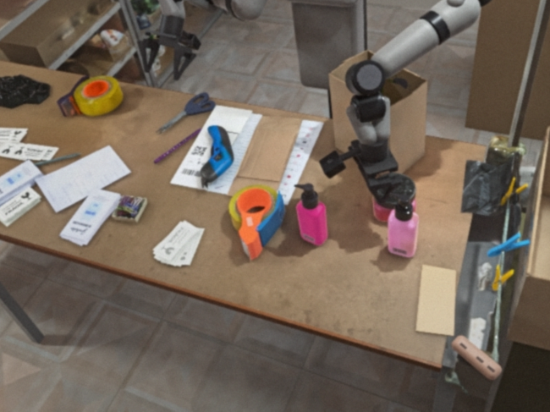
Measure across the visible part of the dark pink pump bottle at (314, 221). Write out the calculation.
Real size: about 5.7 cm
Edges: (299, 223), (326, 221)
Size in pixels = sqrt((326 - 299)^2 + (223 - 221)^2) = 27 px
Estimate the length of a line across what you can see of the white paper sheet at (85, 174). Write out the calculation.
Real size: about 20.5 cm
Edges: (45, 196), (118, 157)
Size in pixels = sqrt((118 - 45)^2 + (196 - 157)^2) = 83 px
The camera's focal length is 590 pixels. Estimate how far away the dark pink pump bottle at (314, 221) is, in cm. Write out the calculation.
Distance from the camera = focal length * real size / size in pixels = 590 * 5.7 / 27 = 124.6 cm
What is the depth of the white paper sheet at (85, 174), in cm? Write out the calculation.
Distance from the camera = focal length * real size / size in pixels = 590 * 20.5 / 83 = 145.7 cm
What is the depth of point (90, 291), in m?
2.390
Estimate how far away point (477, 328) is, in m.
1.165
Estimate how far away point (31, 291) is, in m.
2.429
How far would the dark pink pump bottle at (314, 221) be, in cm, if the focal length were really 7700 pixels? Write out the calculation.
Distance from the camera = focal length * real size / size in pixels = 7700 * 5.7 / 27 = 1625.6 cm
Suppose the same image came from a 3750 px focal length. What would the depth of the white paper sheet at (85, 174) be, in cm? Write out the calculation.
Distance from the camera = focal length * real size / size in pixels = 3750 * 20.5 / 83 = 926.2 cm
